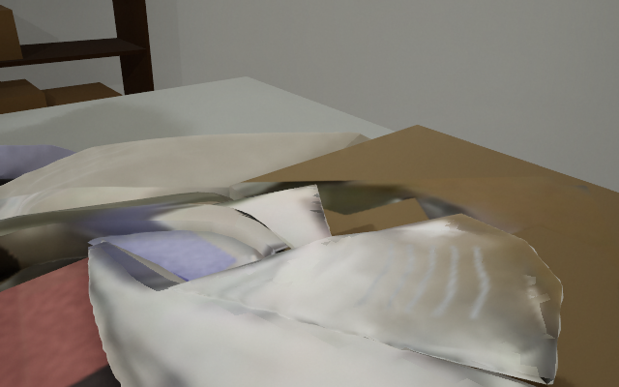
What's the straight distance from the surface at (63, 287) over to the surface at (329, 264)? No need to be exact.
=> ~11 cm
distance from camera to the surface at (329, 264)? No need to be exact.
=> Maybe 19 cm.
which one closer to camera, the surface at (169, 172) or the surface at (63, 287)?
=> It's the surface at (63, 287).
I'd like the distance from the camera to the surface at (297, 218). No need to be exact.
=> About 25 cm from the camera.
